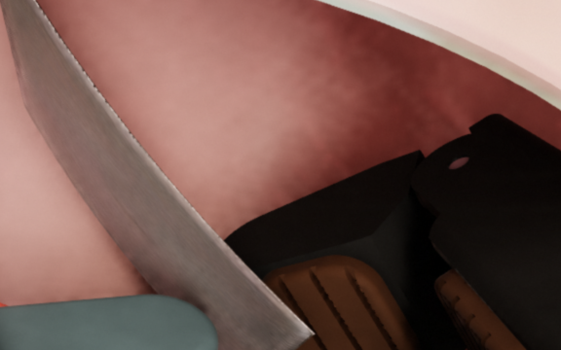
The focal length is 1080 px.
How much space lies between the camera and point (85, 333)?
0.113m

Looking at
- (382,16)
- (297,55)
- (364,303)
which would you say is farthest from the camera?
(297,55)

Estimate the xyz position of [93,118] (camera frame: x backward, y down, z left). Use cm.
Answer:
(-11.0, -0.6, 1.9)

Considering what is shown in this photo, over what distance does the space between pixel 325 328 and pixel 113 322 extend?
22 millimetres

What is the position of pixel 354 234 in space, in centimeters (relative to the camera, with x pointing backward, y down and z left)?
(-11.3, 0.6, -0.8)

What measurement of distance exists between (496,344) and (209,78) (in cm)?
9.3

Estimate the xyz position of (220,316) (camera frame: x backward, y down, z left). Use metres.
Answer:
(-0.124, 0.016, 0.007)

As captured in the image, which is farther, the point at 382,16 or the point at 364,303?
the point at 364,303

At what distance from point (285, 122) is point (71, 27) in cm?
3.5

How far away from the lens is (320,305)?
0.377 ft

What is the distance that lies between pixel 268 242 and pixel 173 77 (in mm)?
54

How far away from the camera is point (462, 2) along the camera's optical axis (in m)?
0.071

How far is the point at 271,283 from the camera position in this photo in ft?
0.380

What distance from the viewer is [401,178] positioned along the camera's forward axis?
118 mm

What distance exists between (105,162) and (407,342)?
0.038 metres

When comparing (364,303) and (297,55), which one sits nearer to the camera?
(364,303)

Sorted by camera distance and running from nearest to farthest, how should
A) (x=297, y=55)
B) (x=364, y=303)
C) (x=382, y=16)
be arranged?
(x=382, y=16) → (x=364, y=303) → (x=297, y=55)

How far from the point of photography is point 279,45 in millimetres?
174

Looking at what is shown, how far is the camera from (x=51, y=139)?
139mm

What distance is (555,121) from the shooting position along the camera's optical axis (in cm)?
14.5

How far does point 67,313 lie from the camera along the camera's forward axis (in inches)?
4.53

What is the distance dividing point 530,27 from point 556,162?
31mm
